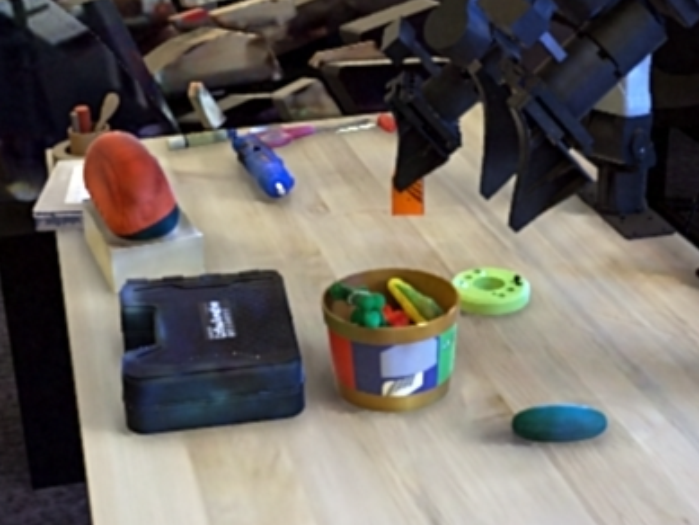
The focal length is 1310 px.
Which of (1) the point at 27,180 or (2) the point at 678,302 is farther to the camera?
(1) the point at 27,180

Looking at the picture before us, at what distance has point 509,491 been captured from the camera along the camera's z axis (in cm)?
115.6

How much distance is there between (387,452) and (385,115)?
955 millimetres

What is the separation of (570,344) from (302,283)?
341 millimetres

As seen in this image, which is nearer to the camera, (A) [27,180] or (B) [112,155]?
(B) [112,155]

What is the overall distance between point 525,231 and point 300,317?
14.29 inches

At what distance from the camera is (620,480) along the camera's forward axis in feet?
3.824

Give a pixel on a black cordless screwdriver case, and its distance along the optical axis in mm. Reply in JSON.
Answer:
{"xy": [238, 328], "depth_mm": 1329}

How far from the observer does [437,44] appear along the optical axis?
1.392 metres

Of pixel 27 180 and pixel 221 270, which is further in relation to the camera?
pixel 27 180

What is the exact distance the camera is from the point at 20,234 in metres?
2.474

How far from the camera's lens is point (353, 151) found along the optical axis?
6.511 feet

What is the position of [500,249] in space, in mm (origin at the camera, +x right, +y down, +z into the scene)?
(189, -17, 1636)

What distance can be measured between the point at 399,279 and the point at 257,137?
729 millimetres

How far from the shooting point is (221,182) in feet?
6.178

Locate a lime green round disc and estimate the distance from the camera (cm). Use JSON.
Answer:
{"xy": [475, 295], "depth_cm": 147.3}

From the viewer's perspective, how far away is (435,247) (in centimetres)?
164.8

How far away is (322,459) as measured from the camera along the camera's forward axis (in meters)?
1.214

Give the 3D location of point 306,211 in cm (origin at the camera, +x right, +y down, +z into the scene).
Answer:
(-5.8, -6.9, 177.2)
